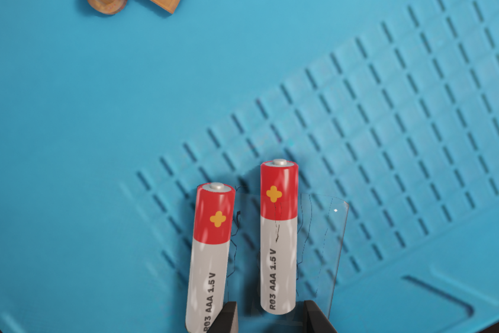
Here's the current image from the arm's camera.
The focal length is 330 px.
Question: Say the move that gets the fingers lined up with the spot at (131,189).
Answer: Approximately 40 millimeters to the left and 41 millimeters up.

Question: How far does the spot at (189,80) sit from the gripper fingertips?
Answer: It's 76 millimeters.

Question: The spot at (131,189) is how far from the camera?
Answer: 96 millimeters from the camera.

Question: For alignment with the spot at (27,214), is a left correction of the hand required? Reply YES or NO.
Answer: YES.

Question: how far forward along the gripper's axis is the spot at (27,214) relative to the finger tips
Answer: It's 6 millimeters.

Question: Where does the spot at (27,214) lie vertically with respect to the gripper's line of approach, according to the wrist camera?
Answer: That's 34 millimeters up, gripper frame.

